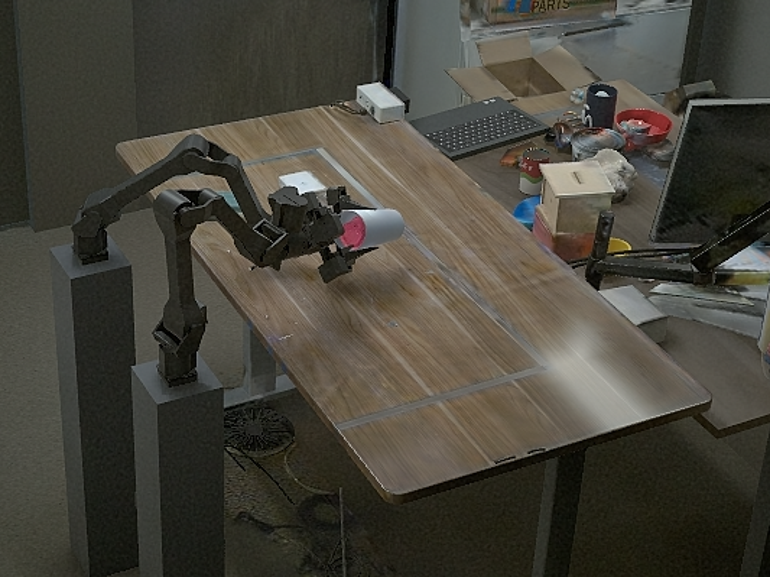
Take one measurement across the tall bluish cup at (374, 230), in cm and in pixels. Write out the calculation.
Real size ≈ 7.9 cm
Endpoints: (369, 209), (378, 245)
Size in the image = √((378 − 369)² + (245 − 209)²) = 37 px
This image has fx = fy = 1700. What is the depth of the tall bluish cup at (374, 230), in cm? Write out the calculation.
Distance = focal length × real size ÷ size in the image = 1700 × 7.9 ÷ 37 = 363.0 cm
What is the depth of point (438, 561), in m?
4.241
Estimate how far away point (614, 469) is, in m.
4.589
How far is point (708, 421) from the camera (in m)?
3.473
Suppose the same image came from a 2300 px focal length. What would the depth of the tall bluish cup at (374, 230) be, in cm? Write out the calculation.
Distance = focal length × real size ÷ size in the image = 2300 × 7.9 ÷ 37 = 491.1 cm
